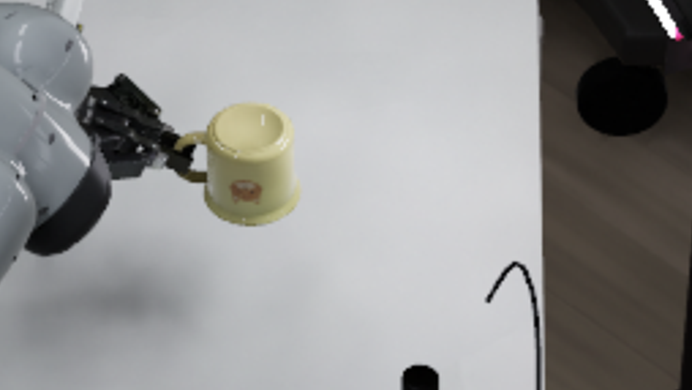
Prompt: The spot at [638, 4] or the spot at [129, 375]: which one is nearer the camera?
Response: spot at [129, 375]

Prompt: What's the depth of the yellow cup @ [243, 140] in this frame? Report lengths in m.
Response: 3.62

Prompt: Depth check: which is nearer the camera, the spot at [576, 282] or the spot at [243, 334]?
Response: spot at [243, 334]

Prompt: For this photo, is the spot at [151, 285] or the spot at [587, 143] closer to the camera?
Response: spot at [151, 285]

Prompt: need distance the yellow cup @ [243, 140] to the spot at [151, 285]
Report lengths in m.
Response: 0.22

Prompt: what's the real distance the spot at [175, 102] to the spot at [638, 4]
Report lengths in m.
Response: 1.02

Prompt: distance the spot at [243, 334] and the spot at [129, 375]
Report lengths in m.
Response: 0.12

